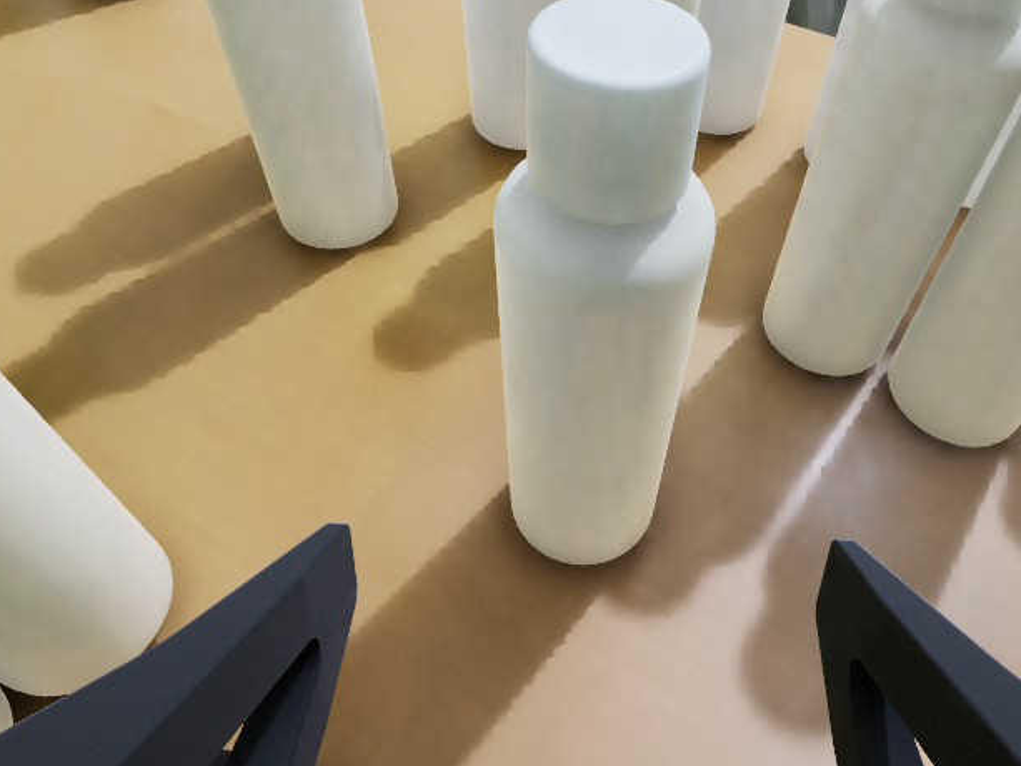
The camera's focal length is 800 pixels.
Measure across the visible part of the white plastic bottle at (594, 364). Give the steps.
Actual size ≈ 3.4 cm
Edges: (501, 357), (684, 372)
Apparent size = sqrt((684 - 501)^2 + (372 - 357)^2) = 184 px
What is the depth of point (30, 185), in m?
0.271
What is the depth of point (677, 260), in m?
0.120
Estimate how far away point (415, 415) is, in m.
0.220
